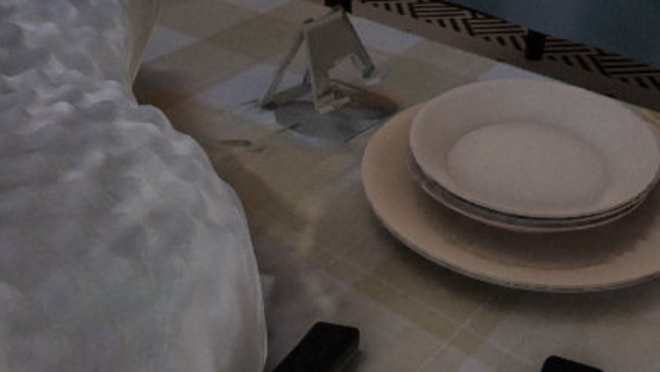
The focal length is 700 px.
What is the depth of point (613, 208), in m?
0.36
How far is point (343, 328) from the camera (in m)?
0.31
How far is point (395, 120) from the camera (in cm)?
44.5
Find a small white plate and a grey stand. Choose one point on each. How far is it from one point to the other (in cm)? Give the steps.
Small white plate: at (553, 129), depth ≈ 44.5 cm
Grey stand: at (326, 40), depth ≈ 45.2 cm
Gap in the image plane ≈ 15.5 cm
Depth gap = 45.2 - 44.5 = 0.7 cm
Total distance = √(gap in the image plane² + depth gap²) = √(15.5² + 0.7²) = 15.5 cm
